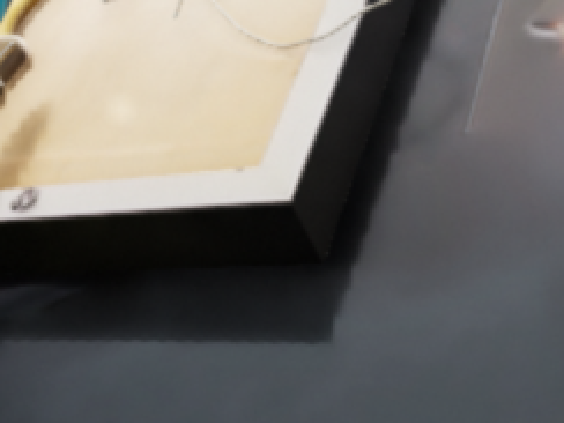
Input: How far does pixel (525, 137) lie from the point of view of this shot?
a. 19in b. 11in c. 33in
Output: a. 19in
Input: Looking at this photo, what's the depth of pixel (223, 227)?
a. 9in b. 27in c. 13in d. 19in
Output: d. 19in
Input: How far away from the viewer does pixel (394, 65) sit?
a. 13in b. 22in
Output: b. 22in
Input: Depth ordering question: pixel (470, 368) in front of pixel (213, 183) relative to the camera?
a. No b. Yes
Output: b. Yes
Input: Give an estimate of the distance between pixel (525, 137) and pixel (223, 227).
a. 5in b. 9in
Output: a. 5in
